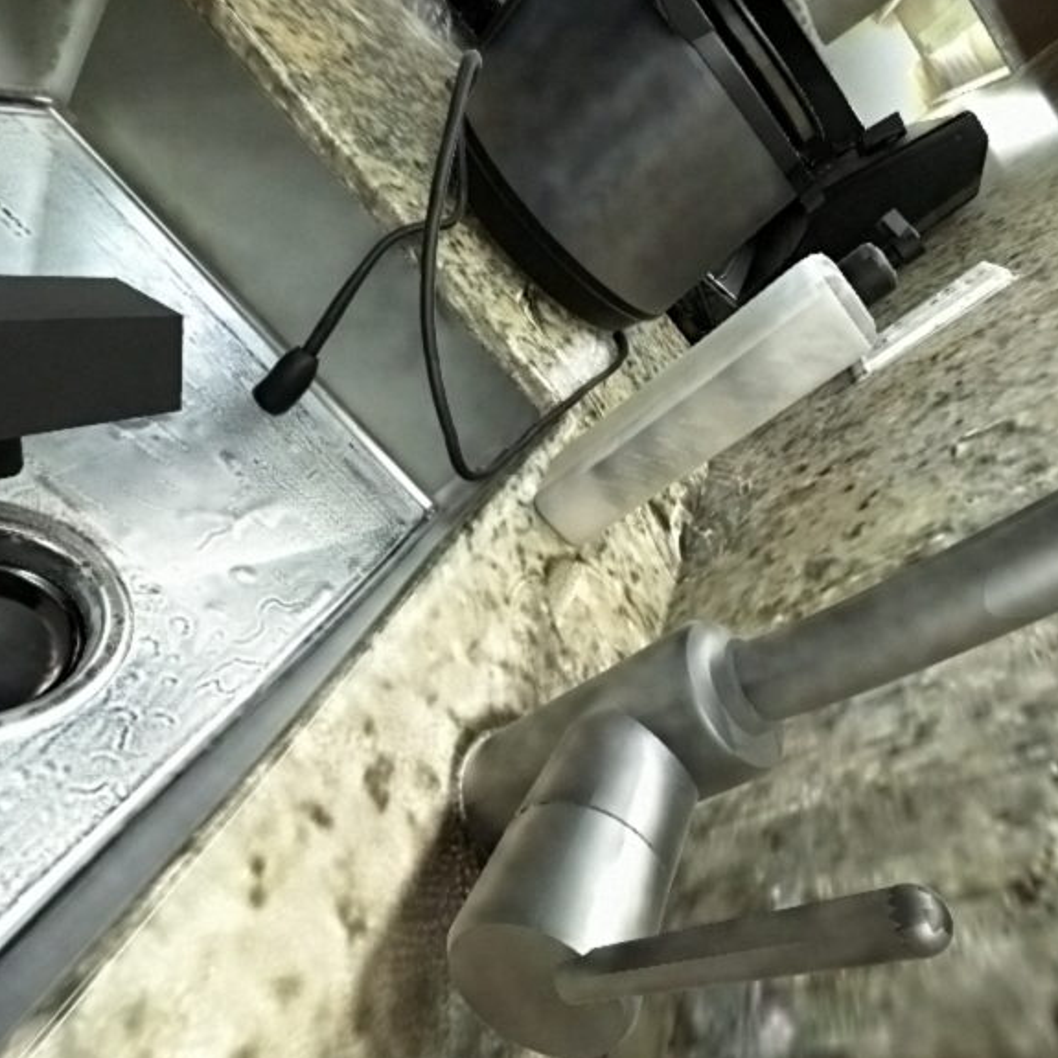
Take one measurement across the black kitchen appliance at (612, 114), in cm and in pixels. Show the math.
Physical size ≈ 19.7 cm
Endpoints: (473, 212), (733, 31)
Size in pixels = √((733 − 473)² + (212 − 31)²) = 317 px
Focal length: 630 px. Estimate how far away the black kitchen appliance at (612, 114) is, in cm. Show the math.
Distance = focal length × physical size ÷ size in pixels = 630 × 19.7 ÷ 317 = 39.2 cm
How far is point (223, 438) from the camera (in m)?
0.41
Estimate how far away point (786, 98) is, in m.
0.41
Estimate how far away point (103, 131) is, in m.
0.43
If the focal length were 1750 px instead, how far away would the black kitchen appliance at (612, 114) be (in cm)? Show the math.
Distance = focal length × physical size ÷ size in pixels = 1750 × 19.7 ÷ 317 = 108.8 cm
